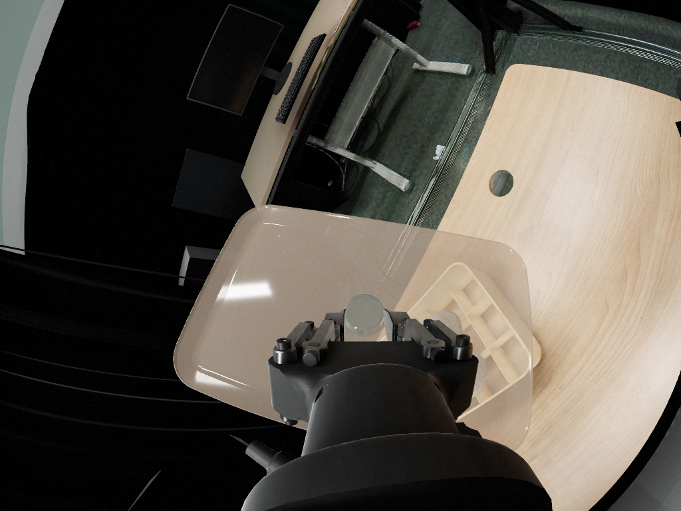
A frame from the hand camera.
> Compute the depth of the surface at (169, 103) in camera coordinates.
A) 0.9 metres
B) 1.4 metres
B) 1.4 metres
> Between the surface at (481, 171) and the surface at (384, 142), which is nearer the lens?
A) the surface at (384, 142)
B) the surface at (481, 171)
B) the surface at (481, 171)
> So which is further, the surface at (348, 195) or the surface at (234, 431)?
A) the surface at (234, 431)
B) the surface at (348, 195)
B) the surface at (348, 195)
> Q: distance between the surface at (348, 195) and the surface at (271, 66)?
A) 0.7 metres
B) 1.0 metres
B) 1.0 metres
